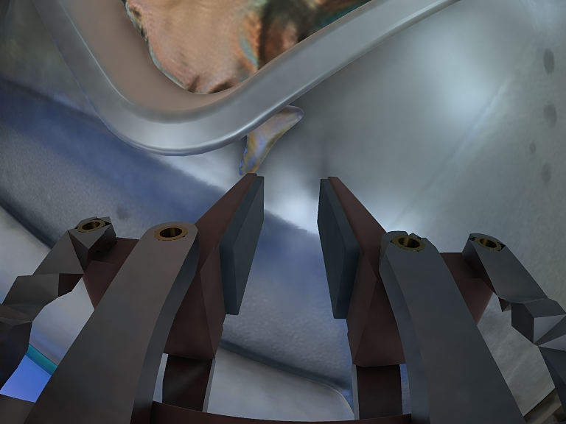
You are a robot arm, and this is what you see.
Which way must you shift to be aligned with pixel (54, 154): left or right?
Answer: left
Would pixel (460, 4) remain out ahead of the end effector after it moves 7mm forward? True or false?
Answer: true
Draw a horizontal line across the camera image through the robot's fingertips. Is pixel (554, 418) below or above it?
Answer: below
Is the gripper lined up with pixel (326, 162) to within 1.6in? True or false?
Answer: true
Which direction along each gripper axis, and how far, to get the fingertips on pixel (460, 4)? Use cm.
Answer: right: 8.4cm, up: 10.0cm, forward: 1.7cm
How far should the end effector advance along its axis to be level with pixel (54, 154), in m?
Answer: approximately 0.022m
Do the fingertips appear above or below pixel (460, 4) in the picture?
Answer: below
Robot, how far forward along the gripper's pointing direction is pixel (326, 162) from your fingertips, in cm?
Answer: approximately 1.7cm
